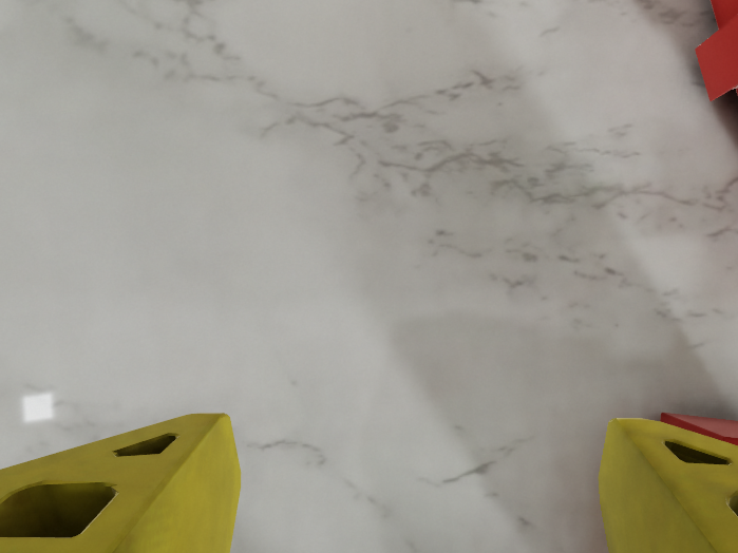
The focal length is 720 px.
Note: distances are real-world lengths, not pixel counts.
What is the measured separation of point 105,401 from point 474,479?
88mm

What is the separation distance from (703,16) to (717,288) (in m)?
0.07

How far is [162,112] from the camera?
171 mm

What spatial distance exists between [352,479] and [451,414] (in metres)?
0.03

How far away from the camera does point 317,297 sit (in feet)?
0.56

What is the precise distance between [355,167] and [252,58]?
3.6 cm

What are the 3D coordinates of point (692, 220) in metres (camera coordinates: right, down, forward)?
(0.077, -0.013, 0.168)

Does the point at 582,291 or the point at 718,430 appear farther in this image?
the point at 582,291

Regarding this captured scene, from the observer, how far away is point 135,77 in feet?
0.56

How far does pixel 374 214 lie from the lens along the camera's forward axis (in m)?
0.17

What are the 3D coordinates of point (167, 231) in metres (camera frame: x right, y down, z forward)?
(-0.047, -0.011, 0.170)

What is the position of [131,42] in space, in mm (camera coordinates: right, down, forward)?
(-57, -56, 172)

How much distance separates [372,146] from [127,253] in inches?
2.48

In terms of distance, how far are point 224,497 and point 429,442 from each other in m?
0.08

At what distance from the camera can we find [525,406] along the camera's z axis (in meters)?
0.17

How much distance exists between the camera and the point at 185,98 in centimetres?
17.1

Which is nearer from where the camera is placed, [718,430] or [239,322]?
[718,430]

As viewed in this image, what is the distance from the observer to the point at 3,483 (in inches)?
2.90

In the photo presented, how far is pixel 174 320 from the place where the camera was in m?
0.17

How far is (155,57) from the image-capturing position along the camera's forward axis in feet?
0.56
